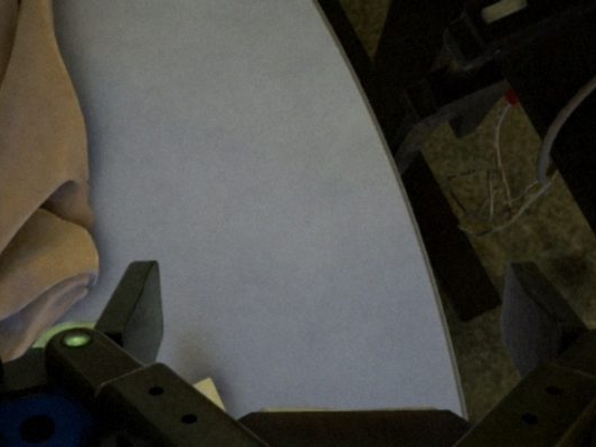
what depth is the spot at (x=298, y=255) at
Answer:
About 0.355 m
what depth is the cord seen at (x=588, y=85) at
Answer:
About 0.325 m
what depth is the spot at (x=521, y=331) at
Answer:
About 0.160 m
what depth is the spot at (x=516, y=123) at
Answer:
About 1.109 m
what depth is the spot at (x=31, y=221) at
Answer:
About 0.347 m
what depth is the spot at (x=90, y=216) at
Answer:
About 0.355 m
